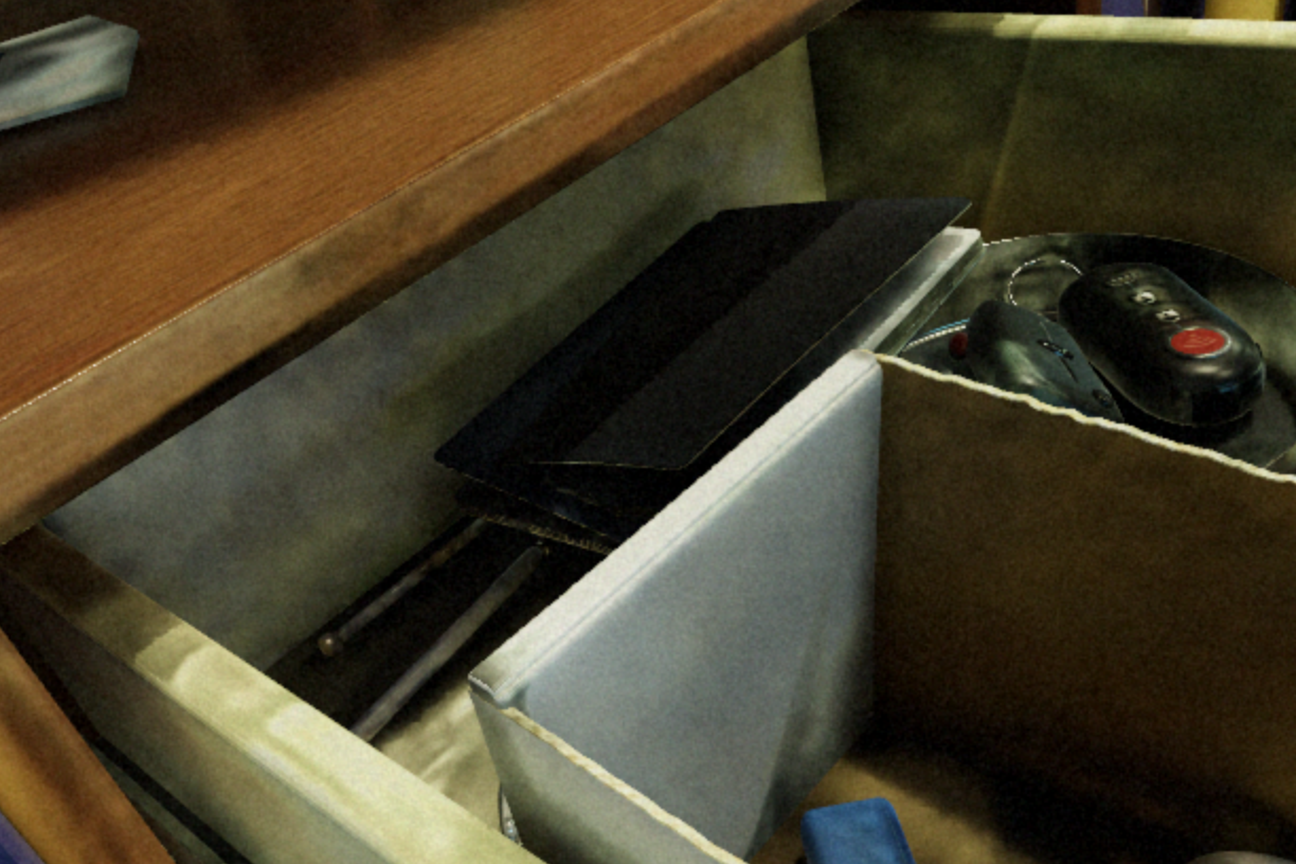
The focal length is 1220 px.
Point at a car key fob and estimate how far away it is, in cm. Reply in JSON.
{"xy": [1225, 375], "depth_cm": 29.4}
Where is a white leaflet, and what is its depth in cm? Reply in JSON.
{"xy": [41, 87], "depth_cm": 31.1}
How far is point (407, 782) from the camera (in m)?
0.177
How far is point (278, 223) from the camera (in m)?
0.212
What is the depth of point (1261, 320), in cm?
32.1
